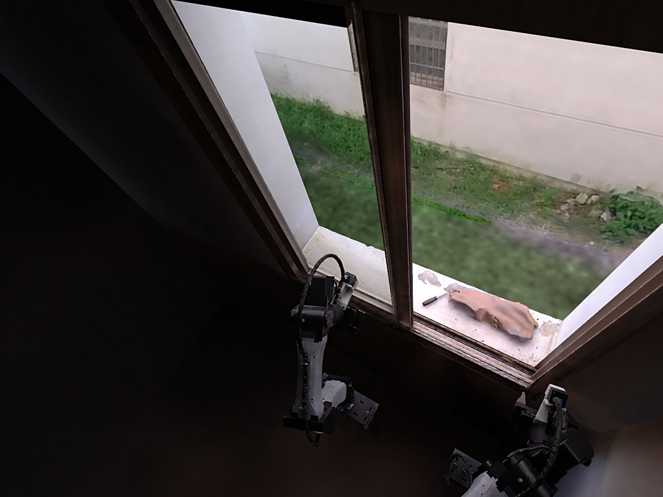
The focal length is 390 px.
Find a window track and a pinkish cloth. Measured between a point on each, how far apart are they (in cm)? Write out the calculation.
Window track: pixel (507, 373), depth ≈ 118.9 cm
Pinkish cloth: pixel (499, 311), depth ≈ 128.6 cm
Offset in the image plane ≈ 17.0 cm
Depth offset = 128.6 − 118.9 = 9.7 cm
Distance = √(offset in the image plane² + depth offset²) = √(17.0² + 9.7²) = 19.6 cm
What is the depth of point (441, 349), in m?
1.274
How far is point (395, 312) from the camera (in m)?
1.200
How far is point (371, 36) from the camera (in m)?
0.447
